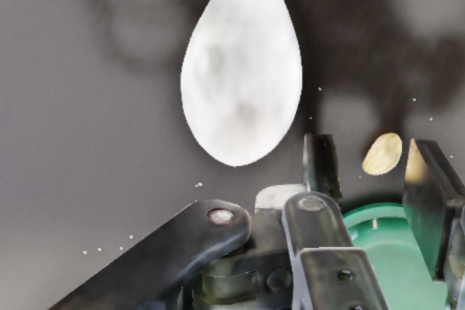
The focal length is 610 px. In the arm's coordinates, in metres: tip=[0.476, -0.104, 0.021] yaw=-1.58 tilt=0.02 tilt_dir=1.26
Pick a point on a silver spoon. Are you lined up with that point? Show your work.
Silver spoon: pixel (220, 68)
Going straight down, the gripper lands at: (359, 141)
Gap right in the picture ~ -0.043 m
Gap up in the picture ~ 0.023 m
Picture right, in the arm's axes = (cos(yaw), sin(yaw)) = (cos(-1.58), sin(-1.58)) = (-0.009, -1.000)
Picture up, in the arm's axes = (-sin(yaw), cos(yaw)) = (1.000, -0.009)
Move = gap right * picture right + gap up * picture up = -0.043 * (-0.009, -1.000) + 0.023 * (1.000, -0.009) = (0.023, 0.043) m
New position = tip + move = (0.476, -0.104) + (0.023, 0.043) = (0.499, -0.061) m
Length of the move = sqrt(0.023**2 + 0.043**2) = 0.049 m
Lined up (within 0.02 m)? 0.049 >= 0.02, so no
